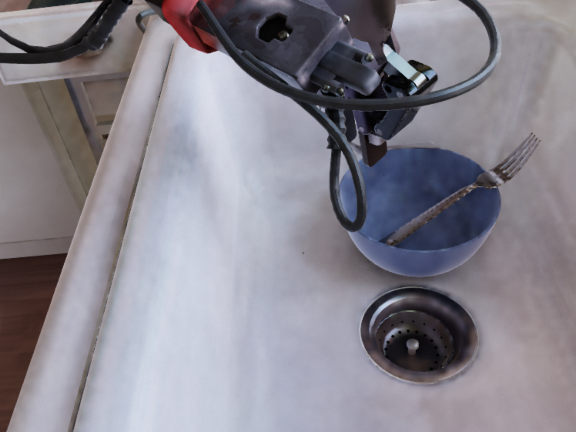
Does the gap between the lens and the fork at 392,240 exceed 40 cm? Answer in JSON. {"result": true}
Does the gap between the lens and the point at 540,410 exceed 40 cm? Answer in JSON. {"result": true}
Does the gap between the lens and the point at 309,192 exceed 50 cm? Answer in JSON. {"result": true}
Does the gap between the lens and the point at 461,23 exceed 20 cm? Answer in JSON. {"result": true}
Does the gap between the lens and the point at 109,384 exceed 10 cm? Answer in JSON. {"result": true}
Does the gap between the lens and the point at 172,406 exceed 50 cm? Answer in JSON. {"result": false}
